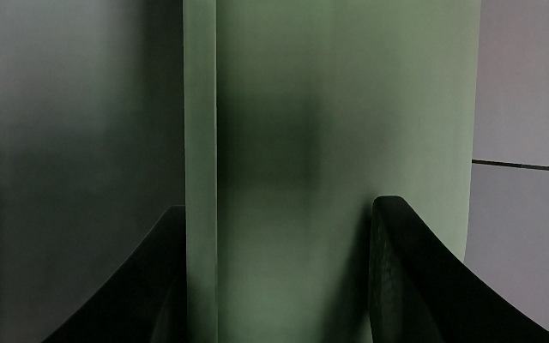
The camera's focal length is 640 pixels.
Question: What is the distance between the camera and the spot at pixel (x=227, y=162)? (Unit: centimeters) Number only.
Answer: 8.8

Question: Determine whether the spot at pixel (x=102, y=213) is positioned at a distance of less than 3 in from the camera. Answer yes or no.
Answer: No

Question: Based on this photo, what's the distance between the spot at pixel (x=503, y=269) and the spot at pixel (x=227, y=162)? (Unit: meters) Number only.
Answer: 0.347

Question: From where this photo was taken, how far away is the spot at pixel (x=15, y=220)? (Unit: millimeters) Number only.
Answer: 131

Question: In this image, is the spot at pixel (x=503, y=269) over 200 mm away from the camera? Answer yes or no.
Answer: Yes

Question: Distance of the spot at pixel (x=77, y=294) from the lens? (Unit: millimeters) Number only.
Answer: 146

